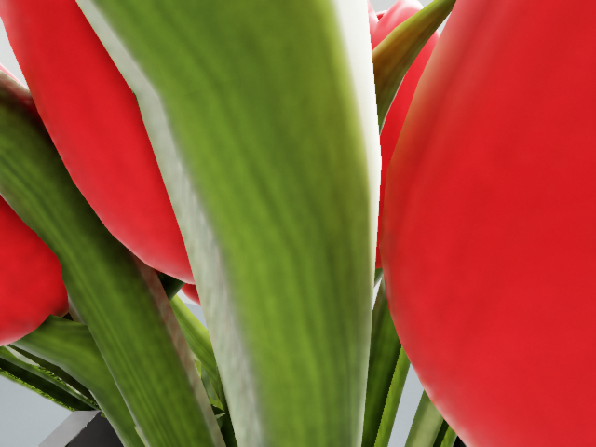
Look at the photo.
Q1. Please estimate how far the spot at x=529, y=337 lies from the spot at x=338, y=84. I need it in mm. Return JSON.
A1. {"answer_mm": 18}

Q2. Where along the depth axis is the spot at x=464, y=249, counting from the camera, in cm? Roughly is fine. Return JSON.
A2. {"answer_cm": 2}

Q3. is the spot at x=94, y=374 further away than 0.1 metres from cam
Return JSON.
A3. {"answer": false}

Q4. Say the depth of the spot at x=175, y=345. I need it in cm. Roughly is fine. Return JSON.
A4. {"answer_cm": 6}

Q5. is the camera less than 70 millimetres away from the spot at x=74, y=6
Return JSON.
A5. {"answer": true}

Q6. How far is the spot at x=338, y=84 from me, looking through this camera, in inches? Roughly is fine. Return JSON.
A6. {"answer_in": 1}

